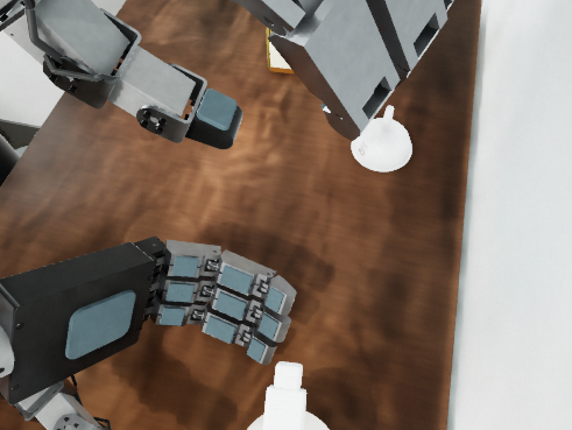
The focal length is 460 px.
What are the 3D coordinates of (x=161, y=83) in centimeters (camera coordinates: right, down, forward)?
(-6.5, -6.8, 24.0)

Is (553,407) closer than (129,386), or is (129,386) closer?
(553,407)

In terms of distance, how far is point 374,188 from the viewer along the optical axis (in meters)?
0.609

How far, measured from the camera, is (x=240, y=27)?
78.0 cm

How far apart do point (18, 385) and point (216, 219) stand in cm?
29.3

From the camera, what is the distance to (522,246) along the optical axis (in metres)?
0.387

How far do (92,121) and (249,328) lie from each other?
16.24 inches

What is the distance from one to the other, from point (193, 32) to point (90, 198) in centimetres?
34.5

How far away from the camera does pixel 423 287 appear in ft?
1.766

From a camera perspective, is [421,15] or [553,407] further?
[553,407]

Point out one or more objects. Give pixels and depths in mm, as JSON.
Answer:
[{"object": "white funnel", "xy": [385, 143], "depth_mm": 603}]

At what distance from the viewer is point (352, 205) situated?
0.597 metres

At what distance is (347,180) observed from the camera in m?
0.617

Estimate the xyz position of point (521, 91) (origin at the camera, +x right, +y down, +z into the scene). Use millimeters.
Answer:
(248, -130, 485)

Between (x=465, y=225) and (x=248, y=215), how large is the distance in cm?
28.8

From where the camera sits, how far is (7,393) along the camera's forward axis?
0.357 meters

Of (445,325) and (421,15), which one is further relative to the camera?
(445,325)

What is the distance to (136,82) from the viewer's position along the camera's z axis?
23.2cm
